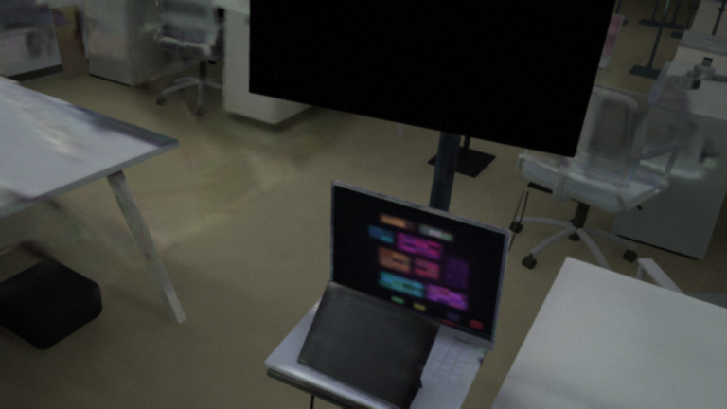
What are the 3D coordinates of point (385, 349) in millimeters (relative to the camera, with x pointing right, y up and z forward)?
(37, -239, 1086)

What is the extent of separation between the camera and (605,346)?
144.1 cm

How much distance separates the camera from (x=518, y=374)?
133.0 cm

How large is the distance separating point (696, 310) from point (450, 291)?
0.783 m

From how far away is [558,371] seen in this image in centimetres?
135.1

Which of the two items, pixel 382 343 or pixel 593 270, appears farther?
pixel 593 270

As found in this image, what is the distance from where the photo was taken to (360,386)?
1.086 metres

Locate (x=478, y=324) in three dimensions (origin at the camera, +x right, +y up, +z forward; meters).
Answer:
(0.207, -0.216, 1.193)

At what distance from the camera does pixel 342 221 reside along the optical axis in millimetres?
1223

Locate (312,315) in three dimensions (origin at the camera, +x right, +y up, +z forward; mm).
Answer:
(-95, -208, 1237)

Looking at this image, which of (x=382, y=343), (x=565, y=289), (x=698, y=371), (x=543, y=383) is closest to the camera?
(x=382, y=343)

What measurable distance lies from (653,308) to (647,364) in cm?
23.5

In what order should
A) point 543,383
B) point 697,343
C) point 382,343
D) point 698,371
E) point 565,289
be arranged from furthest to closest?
1. point 565,289
2. point 697,343
3. point 698,371
4. point 543,383
5. point 382,343

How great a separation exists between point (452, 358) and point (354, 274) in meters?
0.240

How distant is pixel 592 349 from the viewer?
142.7 cm

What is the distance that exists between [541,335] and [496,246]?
43.5 cm

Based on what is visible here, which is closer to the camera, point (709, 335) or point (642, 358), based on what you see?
point (642, 358)

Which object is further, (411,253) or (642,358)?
(642,358)

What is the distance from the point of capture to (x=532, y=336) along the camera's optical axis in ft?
4.746

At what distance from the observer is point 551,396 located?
4.212 ft

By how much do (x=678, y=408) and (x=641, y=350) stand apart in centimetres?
17.1

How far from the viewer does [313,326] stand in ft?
3.713

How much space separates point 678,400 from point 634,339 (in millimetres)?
186
